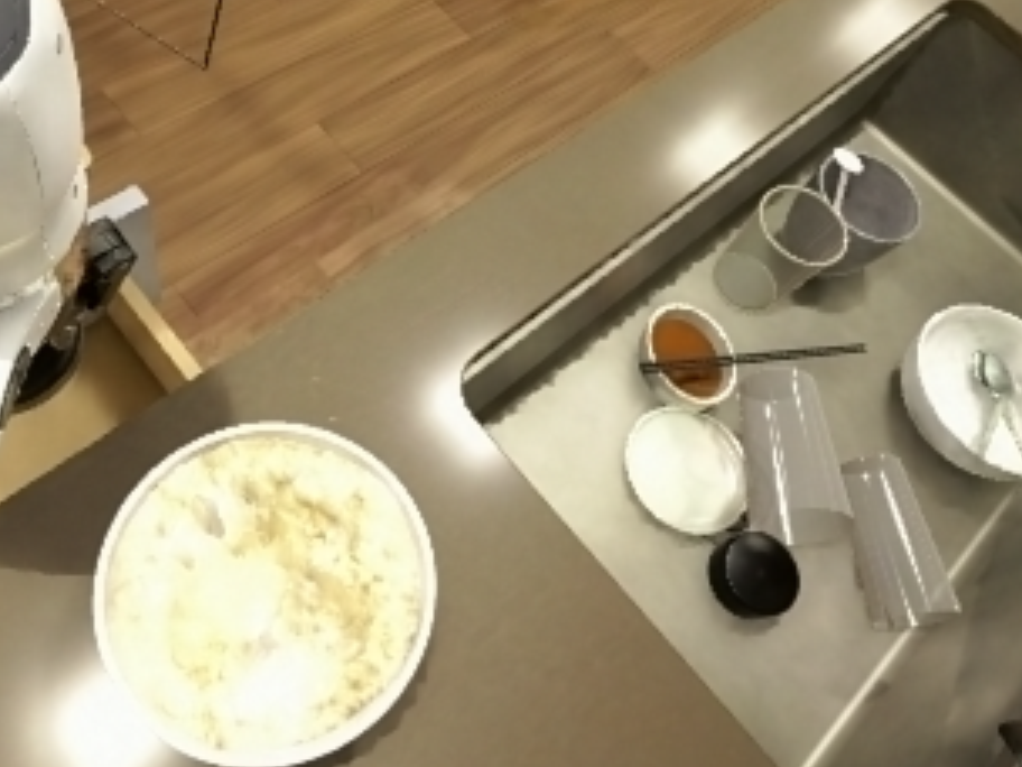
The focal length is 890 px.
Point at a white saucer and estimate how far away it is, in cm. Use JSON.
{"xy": [680, 479], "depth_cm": 78.7}
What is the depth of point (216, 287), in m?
1.620
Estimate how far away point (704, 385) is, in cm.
81.7
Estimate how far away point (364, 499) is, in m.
0.463
